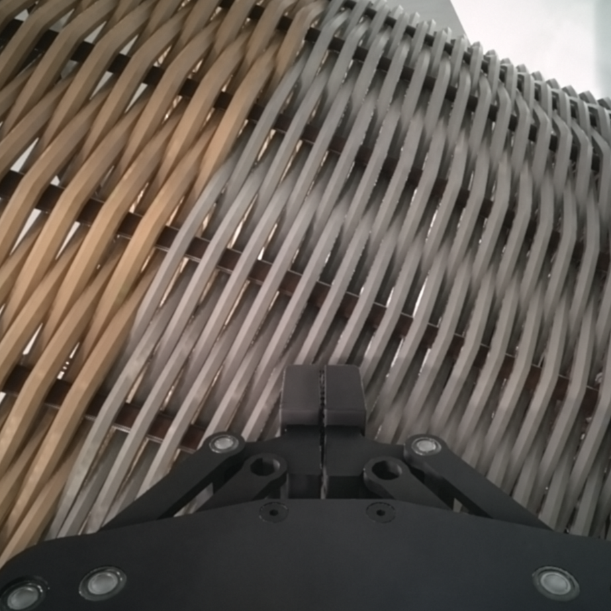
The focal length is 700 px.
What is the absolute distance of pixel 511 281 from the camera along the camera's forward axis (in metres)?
0.17

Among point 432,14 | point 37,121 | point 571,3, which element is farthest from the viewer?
point 432,14

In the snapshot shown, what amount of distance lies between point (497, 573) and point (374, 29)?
0.18m

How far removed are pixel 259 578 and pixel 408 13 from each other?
3.411 feet

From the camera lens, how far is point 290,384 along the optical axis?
14.2 cm

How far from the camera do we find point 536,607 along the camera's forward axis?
8.7 cm

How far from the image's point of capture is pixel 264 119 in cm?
17.9

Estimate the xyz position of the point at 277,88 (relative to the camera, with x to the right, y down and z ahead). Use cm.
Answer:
(-0.7, -5.8, 18.8)

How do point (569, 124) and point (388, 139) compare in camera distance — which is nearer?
point (388, 139)

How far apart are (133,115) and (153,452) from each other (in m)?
0.08

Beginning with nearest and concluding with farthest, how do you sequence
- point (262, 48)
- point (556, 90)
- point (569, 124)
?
point (262, 48), point (569, 124), point (556, 90)

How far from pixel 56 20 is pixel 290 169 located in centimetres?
7.5

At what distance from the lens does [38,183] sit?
0.16 m

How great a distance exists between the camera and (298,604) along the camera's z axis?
3.46 inches

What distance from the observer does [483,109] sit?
200 mm

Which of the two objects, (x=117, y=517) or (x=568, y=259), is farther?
(x=568, y=259)

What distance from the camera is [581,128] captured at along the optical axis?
219 mm

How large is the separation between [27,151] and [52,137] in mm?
872

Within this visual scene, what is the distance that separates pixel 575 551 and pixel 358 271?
0.09m

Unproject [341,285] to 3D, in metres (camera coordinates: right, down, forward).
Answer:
(0.008, -0.005, 0.163)

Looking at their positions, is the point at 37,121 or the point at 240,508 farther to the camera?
the point at 37,121

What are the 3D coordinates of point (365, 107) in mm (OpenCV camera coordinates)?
(16, -54, 191)

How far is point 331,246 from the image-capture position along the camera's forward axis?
168 mm
